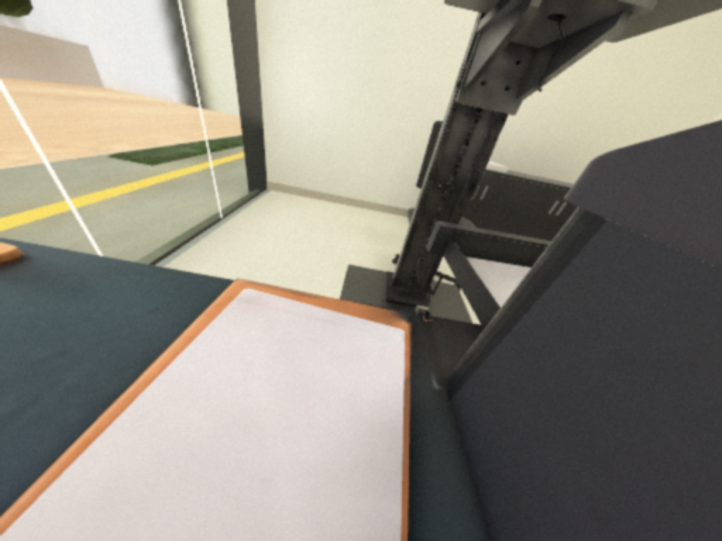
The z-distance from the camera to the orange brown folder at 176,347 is 21.3 centimetres.
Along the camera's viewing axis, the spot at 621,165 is 11.4 centimetres out.
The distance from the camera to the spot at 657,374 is 9.0 centimetres.
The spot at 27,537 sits 11.7 centimetres from the camera.
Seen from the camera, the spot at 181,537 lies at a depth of 12.6 centimetres.
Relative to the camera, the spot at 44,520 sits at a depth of 12.2 centimetres.
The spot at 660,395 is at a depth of 8.9 centimetres.
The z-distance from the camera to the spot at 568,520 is 11.3 centimetres.
